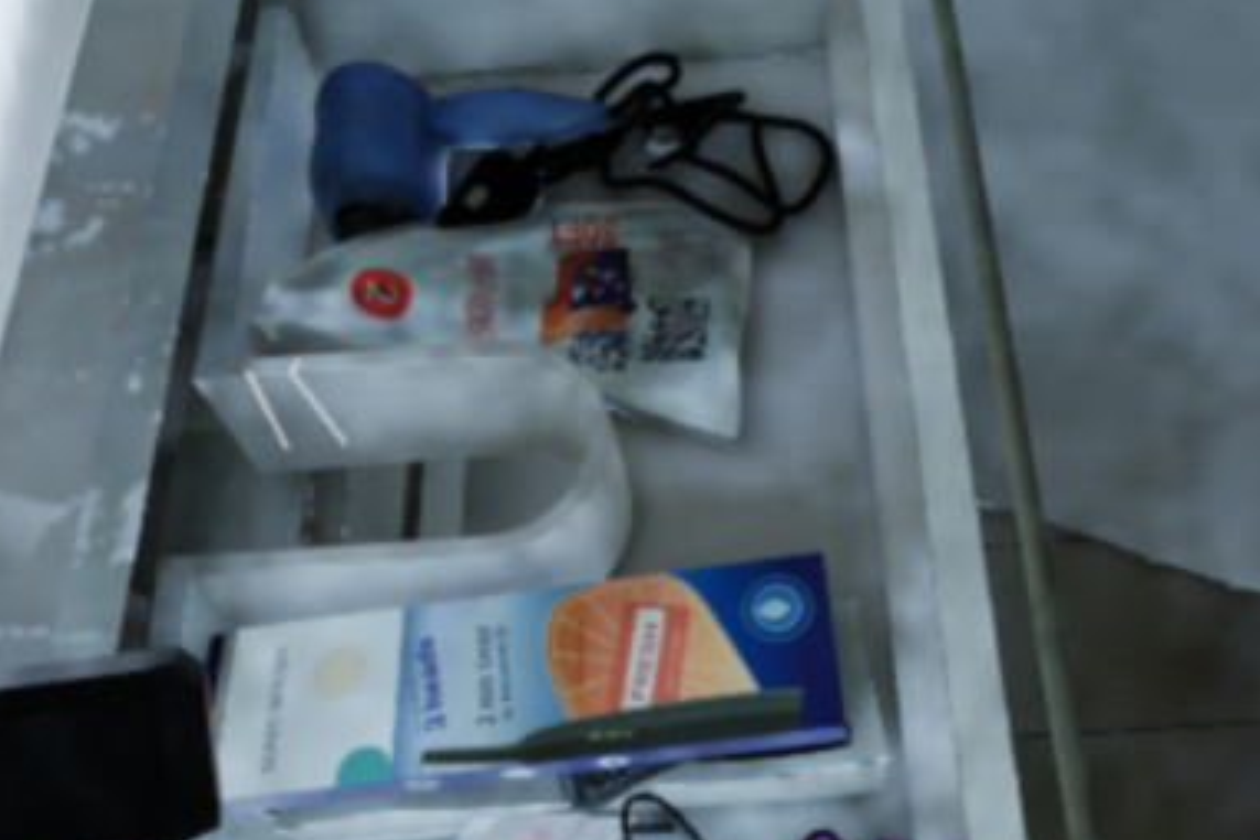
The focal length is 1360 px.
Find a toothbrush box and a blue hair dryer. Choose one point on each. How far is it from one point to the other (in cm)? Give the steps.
Toothbrush box: pixel (686, 682), depth ≈ 58.5 cm
Blue hair dryer: pixel (395, 120), depth ≈ 76.8 cm
Offset in the image plane ≈ 33.6 cm
Depth offset = 76.8 − 58.5 = 18.3 cm
Straight-line distance = √(offset in the image plane² + depth offset²) = √(33.6² + 18.3²) = 38.3 cm
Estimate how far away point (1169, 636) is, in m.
1.299
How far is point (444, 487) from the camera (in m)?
1.002
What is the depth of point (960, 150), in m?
0.607
